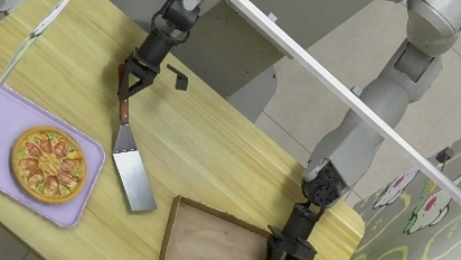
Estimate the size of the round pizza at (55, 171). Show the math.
Real span ≈ 16.9 cm
Opposite edges: (20, 136), (77, 193)
Span in pixels = sqrt((77 - 20)^2 + (193 - 136)^2) = 81 px
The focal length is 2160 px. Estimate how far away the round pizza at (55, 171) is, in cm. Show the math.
Depth = focal length * real span / span in pixels = 2160 * 16.9 / 81 = 450.7 cm
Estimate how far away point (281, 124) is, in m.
5.747
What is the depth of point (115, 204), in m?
4.558
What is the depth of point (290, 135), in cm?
574.8
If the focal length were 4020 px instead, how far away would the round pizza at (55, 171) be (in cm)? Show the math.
Depth = focal length * real span / span in pixels = 4020 * 16.9 / 81 = 838.7 cm
